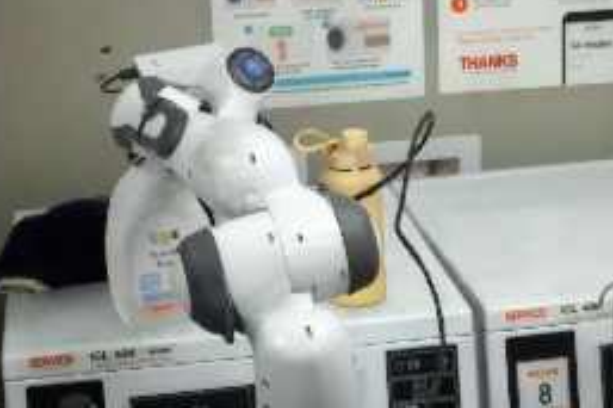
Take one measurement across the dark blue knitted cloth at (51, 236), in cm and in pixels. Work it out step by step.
Physical size ≈ 13.2 cm
Endpoints: (51, 207), (51, 292)
Apparent size = 292 - 207 = 85 px
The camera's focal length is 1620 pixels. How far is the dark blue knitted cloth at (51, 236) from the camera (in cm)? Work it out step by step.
Distance = focal length * physical size / apparent size = 1620 * 13.2 / 85 = 251.6 cm
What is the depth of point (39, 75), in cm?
298.5
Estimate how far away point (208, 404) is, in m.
2.324
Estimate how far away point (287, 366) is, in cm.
161.3
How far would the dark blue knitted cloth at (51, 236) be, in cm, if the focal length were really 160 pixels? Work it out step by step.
Distance = focal length * physical size / apparent size = 160 * 13.2 / 85 = 24.8 cm
